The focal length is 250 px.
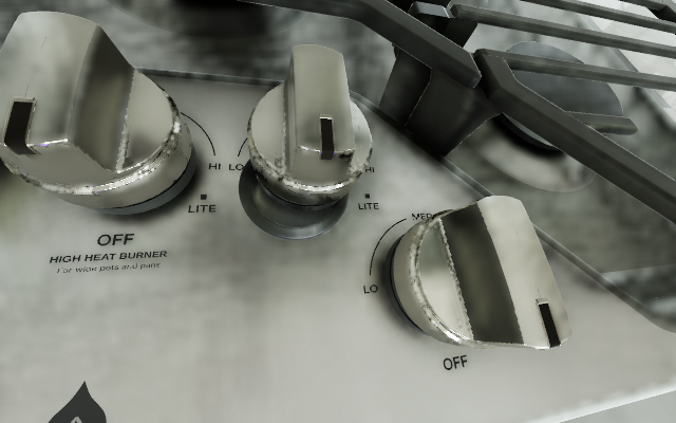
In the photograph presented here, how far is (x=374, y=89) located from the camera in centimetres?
18.2

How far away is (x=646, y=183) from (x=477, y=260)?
8.6cm

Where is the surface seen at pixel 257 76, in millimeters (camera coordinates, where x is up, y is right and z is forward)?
(90, -54, 164)

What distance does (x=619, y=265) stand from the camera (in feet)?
0.514

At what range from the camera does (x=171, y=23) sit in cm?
16.7

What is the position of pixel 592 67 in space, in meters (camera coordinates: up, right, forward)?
(0.072, 0.127, 0.123)

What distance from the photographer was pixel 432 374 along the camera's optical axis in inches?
3.29

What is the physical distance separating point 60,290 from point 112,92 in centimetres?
5.8

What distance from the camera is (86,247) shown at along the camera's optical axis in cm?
7.6

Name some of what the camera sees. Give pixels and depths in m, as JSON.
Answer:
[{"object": "stove knob", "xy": [77, 102], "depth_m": 0.053}, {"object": "cast iron grate", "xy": [445, 111], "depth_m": 0.112}]

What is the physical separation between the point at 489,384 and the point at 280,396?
0.235ft

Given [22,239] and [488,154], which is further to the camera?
[488,154]

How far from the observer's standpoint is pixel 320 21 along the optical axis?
0.205 metres

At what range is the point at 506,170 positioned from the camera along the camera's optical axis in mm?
173

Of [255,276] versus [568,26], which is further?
[568,26]

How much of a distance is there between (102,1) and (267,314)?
23.6 cm

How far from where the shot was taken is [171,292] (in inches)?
3.01

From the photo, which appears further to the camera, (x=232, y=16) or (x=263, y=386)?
(x=232, y=16)
